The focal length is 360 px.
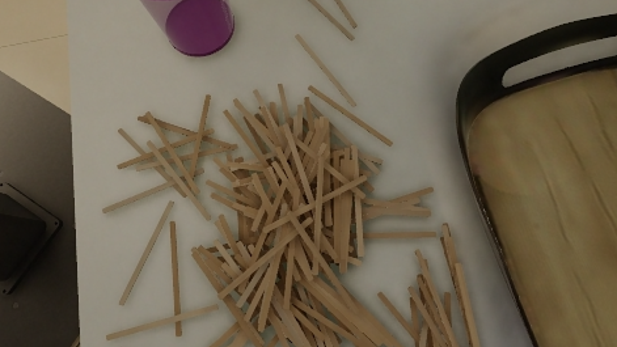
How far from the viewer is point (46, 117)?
0.805m

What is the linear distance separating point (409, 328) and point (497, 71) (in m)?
0.255

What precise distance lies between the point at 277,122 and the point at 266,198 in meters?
0.087

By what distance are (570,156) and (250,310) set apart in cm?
34.0

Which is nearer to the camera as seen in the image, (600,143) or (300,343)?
(300,343)

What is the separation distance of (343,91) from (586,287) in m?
0.291

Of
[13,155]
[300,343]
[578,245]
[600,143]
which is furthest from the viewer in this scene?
[13,155]

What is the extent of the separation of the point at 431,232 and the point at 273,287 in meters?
0.156

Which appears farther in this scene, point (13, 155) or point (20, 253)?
point (13, 155)

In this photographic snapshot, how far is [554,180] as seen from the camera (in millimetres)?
356

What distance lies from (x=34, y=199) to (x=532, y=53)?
3.002ft

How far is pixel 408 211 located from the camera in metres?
0.346

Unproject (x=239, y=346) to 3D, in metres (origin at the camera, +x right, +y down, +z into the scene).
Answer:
(-0.063, 0.156, 0.319)

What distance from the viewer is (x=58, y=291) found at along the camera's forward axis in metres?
0.705

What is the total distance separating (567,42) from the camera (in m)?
0.358

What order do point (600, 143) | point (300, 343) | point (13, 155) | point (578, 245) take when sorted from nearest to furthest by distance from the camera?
1. point (300, 343)
2. point (578, 245)
3. point (600, 143)
4. point (13, 155)

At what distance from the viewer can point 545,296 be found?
0.328 meters

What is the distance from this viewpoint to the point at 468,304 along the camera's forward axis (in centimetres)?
31.6

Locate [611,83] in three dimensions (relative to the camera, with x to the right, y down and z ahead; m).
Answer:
(0.311, -0.093, 0.382)

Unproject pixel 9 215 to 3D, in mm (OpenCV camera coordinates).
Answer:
(-550, 77, 643)

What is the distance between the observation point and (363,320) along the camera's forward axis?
0.318m

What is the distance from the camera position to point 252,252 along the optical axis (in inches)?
12.81

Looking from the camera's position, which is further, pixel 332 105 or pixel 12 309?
pixel 12 309
